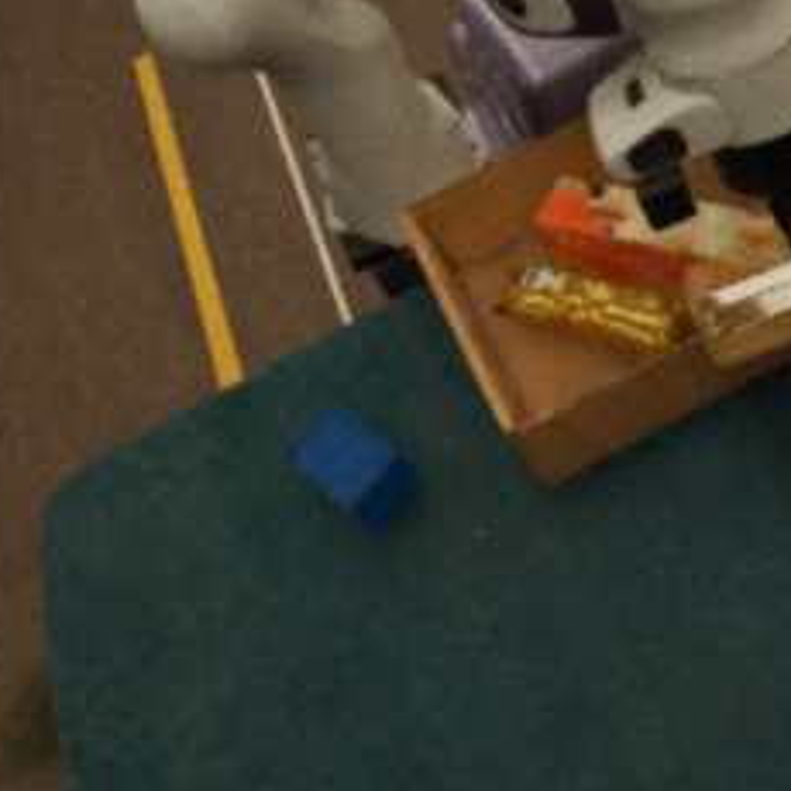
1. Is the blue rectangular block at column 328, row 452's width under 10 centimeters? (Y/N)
Y
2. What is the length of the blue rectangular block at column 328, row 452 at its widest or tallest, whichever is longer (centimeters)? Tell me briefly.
I'd guess 11.3 centimeters.
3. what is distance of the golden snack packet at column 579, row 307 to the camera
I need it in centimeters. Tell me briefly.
It's about 88.6 centimeters away.
